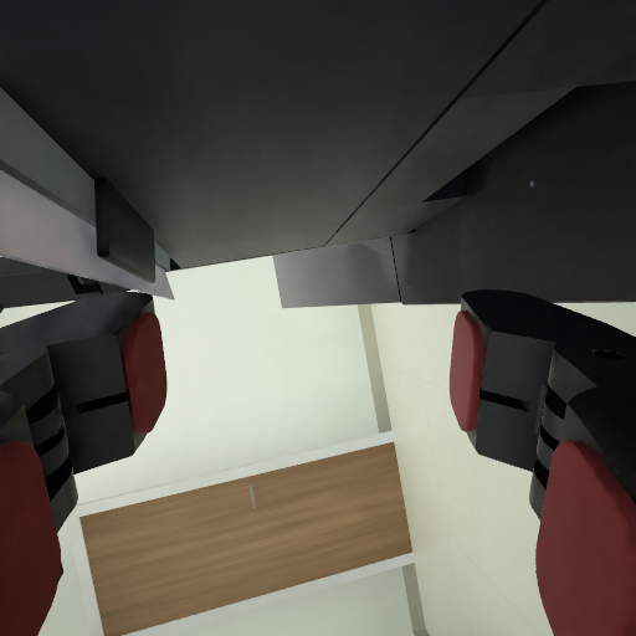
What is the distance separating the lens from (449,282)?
0.985 feet

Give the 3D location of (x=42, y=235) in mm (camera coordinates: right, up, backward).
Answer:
(-60, 18, -96)

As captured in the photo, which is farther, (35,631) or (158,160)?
(158,160)

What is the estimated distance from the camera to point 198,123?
108 mm

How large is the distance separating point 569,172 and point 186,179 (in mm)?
152

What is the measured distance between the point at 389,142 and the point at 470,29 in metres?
0.054

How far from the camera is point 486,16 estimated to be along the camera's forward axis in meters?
0.087

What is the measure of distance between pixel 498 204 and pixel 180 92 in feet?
0.610

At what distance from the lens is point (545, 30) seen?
9.4cm

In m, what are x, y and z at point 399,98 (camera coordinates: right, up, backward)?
(0.021, 0.057, -0.114)

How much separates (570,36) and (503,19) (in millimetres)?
22

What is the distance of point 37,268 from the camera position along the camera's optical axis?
0.393 meters

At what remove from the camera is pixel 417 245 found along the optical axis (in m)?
0.339

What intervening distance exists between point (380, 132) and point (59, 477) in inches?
5.10

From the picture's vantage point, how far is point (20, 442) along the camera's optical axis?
0.239 ft

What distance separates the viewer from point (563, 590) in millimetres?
71

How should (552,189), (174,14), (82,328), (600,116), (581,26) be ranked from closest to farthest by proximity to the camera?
(174,14) < (581,26) < (82,328) < (600,116) < (552,189)

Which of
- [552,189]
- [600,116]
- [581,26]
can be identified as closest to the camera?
[581,26]

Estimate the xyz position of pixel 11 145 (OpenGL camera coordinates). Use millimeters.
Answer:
(-59, 33, -84)

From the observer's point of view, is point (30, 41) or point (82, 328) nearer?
point (30, 41)

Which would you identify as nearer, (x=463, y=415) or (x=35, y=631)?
(x=35, y=631)

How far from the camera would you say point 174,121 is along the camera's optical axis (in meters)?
0.105

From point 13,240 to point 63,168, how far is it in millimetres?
36
